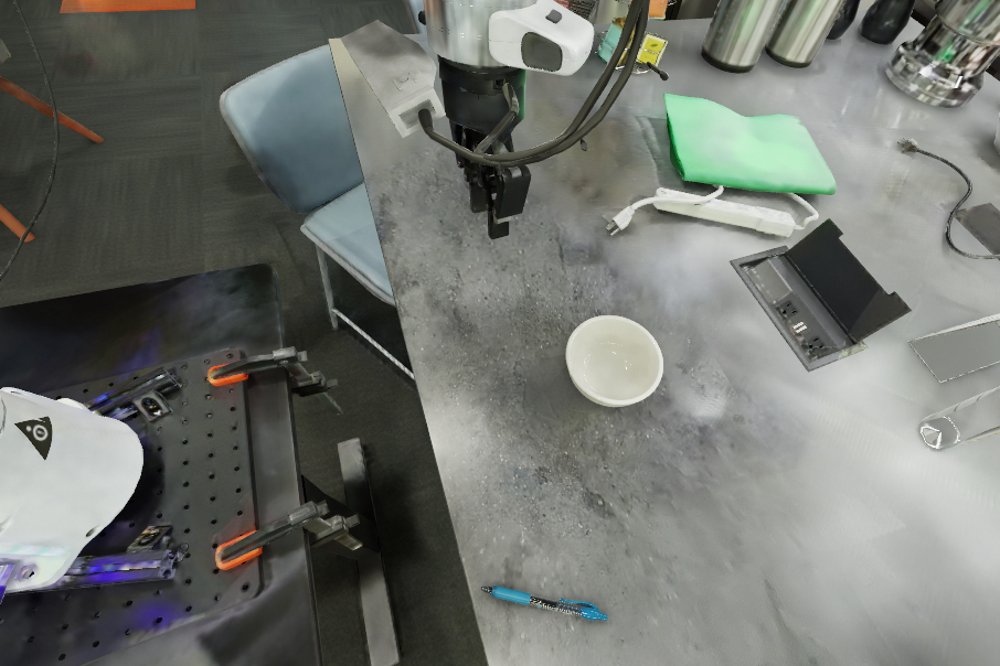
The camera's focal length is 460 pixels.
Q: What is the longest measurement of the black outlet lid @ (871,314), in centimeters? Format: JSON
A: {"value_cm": 19.7}
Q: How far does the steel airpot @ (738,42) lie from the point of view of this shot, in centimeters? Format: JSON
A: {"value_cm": 109.1}
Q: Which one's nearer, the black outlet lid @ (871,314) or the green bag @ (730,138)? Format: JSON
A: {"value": "black outlet lid"}
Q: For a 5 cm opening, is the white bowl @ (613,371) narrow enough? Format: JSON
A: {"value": false}
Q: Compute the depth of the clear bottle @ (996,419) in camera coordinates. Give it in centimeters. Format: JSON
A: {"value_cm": 57.6}
